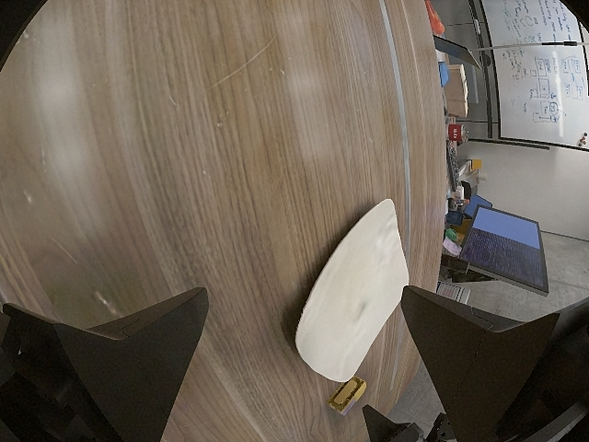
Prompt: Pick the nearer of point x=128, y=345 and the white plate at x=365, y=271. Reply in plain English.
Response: Point x=128, y=345 is nearer.

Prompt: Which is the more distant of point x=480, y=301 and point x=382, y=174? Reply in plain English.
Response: The more distant is point x=480, y=301.

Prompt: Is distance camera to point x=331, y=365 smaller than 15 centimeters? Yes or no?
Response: No.

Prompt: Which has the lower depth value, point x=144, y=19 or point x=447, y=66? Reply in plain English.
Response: Point x=144, y=19, by the look of it.

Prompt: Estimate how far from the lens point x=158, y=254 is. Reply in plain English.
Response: 14.6 centimeters.

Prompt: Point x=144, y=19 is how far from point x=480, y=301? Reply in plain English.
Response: Estimated: 161.8 centimeters.

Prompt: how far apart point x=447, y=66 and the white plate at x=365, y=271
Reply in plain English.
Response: About 108.4 centimeters apart.

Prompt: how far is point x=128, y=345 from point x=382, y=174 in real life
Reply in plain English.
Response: Looks like 32.1 centimeters.

